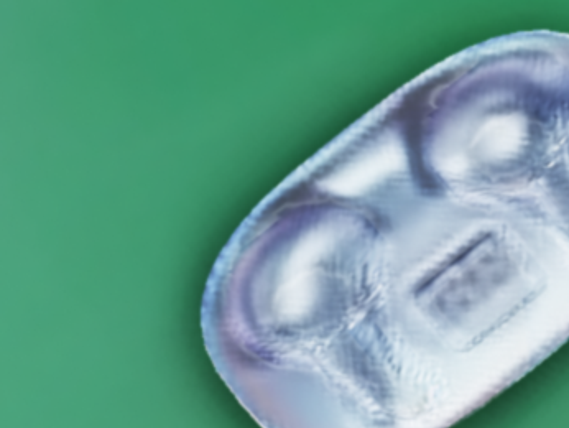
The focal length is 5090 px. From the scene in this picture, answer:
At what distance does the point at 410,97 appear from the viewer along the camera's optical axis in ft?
1.965

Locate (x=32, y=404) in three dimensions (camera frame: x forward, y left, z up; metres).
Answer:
(0.602, 0.030, -0.022)

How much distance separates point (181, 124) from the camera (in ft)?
2.002

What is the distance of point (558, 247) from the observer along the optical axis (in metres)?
0.594

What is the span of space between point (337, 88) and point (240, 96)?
0.038 feet

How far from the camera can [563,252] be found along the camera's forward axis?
59.4 cm

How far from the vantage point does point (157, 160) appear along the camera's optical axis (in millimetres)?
609

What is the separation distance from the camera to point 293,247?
1.968 feet

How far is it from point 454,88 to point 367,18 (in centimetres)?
1.8

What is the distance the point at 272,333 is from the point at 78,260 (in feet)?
0.084

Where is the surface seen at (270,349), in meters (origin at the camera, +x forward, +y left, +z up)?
(0.593, 0.002, -0.016)

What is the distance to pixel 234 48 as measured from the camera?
24.11 inches

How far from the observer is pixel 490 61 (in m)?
0.600

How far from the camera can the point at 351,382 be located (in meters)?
0.595

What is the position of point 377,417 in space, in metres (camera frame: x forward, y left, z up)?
(0.589, -0.011, -0.023)
